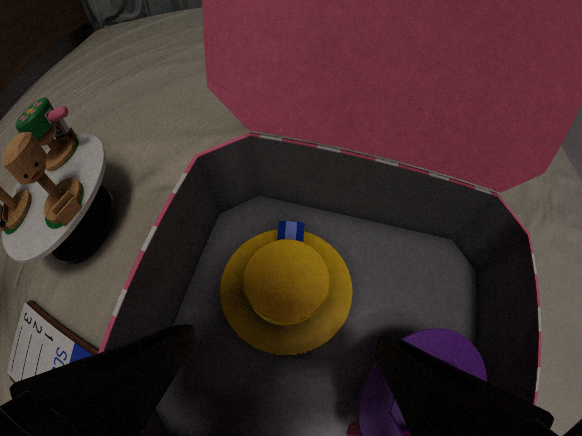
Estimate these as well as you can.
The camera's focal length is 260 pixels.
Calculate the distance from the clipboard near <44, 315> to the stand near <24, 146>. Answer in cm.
21.2 cm
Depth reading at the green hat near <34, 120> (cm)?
15.4 cm
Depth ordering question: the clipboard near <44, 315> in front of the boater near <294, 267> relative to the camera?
Nope
